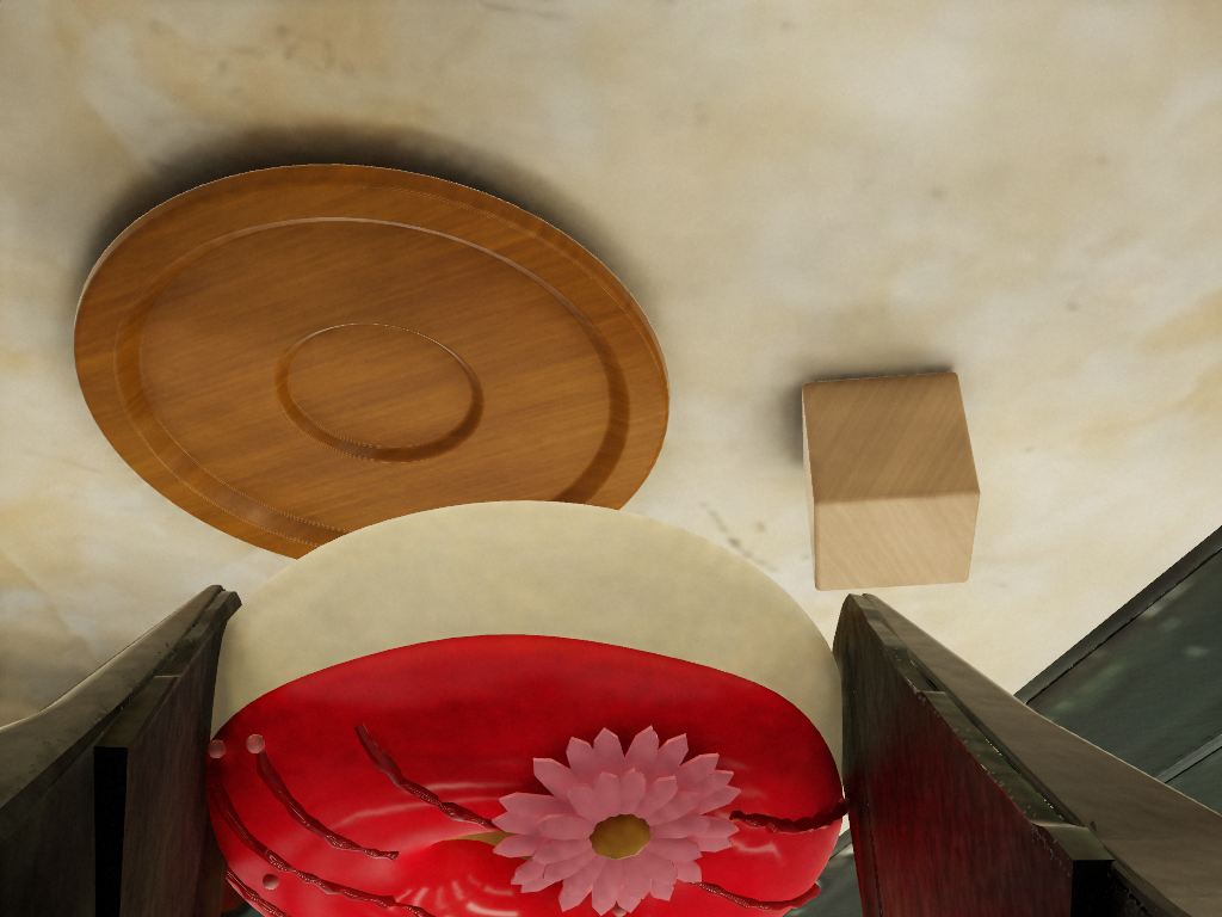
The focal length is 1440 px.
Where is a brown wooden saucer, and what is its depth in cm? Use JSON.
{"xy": [287, 340], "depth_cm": 25.5}
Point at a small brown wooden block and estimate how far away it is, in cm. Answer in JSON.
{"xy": [878, 473], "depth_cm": 26.1}
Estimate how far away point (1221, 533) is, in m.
0.322
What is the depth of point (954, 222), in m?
0.245
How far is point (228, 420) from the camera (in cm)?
27.2
